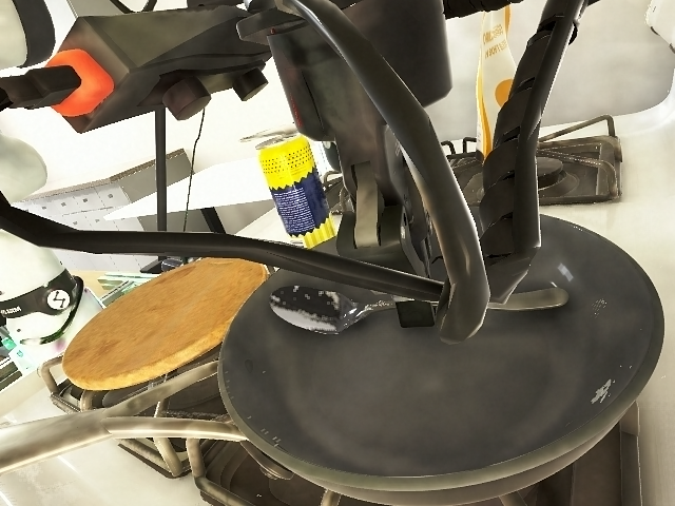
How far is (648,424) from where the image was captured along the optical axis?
0.19 metres

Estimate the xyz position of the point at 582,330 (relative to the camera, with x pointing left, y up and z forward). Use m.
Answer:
(-0.121, -0.038, 0.187)

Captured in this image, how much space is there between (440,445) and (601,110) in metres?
0.66

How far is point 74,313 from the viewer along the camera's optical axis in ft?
2.27

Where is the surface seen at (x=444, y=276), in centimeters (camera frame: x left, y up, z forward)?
(-7.6, -1.7, 27.0)

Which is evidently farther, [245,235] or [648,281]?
[245,235]

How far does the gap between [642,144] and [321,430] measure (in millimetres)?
549

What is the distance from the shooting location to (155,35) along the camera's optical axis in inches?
5.22

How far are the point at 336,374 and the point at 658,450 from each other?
0.16 m

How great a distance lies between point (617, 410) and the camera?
113 mm

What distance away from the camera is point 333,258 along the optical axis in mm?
89

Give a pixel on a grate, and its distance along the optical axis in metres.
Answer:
[173,462], 0.231 metres

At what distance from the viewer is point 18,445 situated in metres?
0.14

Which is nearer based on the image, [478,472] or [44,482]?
[478,472]

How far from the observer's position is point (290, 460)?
12.9cm

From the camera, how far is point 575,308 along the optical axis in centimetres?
19.8

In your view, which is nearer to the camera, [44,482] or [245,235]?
[44,482]

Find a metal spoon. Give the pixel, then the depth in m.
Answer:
(297, 305), 0.258 m

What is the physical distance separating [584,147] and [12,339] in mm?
992
